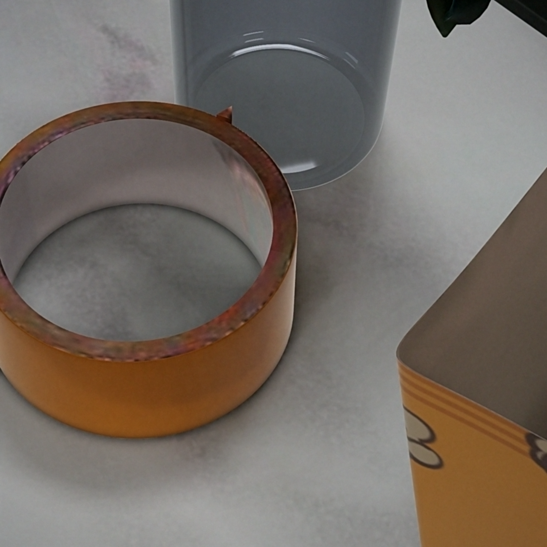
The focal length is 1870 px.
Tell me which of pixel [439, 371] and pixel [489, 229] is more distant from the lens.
pixel [489, 229]
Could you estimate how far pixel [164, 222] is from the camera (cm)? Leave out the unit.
58.4
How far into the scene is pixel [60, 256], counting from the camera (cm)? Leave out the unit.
57.5
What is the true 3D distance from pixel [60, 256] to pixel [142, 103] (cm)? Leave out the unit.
5.6
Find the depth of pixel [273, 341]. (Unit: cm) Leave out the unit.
53.8
